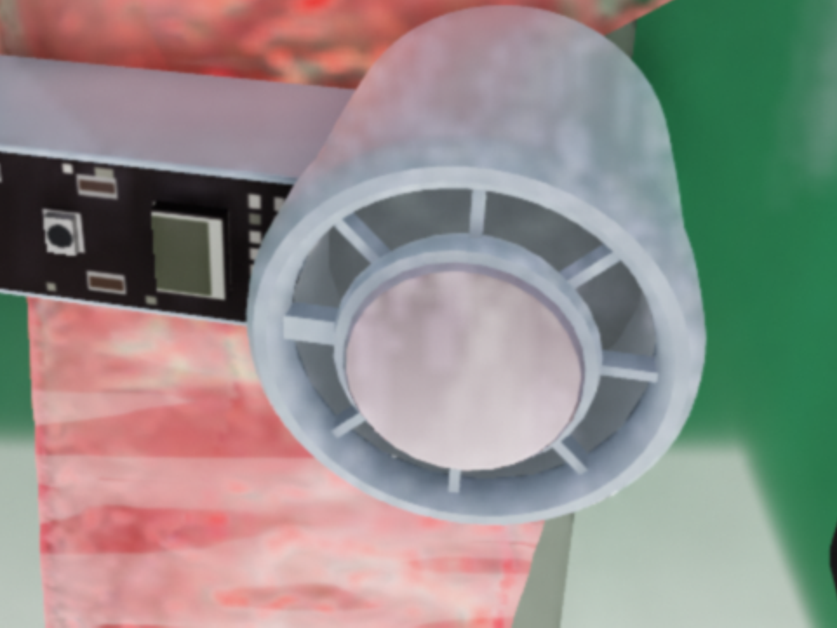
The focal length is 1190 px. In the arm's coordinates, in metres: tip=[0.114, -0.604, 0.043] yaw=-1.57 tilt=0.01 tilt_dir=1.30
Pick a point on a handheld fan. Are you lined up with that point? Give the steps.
Handheld fan: pixel (373, 244)
Where the gripper would land: (372, 285)
Error right in the picture ≈ 0.000 m
Error up in the picture ≈ 0.003 m
Picture right, in the arm's axes = (cos(yaw), sin(yaw)) = (cos(-1.57), sin(-1.57)) = (0.001, -1.000)
Picture up, in the arm's axes = (-sin(yaw), cos(yaw)) = (1.000, 0.001)
Move = error right × picture right + error up × picture up = 0.000 × (0.001, -1.000) + 0.003 × (1.000, 0.001) = (0.003, 0.000) m
Goal = tip + move = (0.114, -0.604) + (0.003, 0.000) = (0.117, -0.604) m
Distance to move = √(0.003² + 0.000²) = 0.003 m
Lined up (within 0.02 m)? 0.003 < 0.02, so yes
